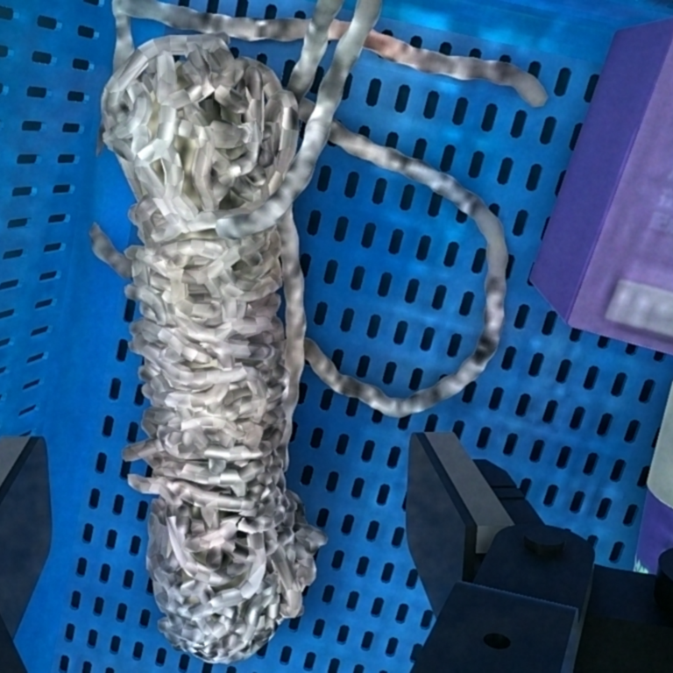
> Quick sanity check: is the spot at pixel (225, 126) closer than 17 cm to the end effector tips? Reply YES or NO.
YES
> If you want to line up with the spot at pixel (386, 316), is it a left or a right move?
Right, that's it.
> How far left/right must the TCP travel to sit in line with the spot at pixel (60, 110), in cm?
4.0 cm to the left, roughly.
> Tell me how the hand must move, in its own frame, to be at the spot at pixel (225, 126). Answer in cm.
It's 0.1 cm to the left, 5.8 cm up and 6.3 cm forward.
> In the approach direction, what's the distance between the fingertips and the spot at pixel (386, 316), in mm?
Approximately 93 mm.
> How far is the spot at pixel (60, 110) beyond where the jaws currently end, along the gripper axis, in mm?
About 78 mm.
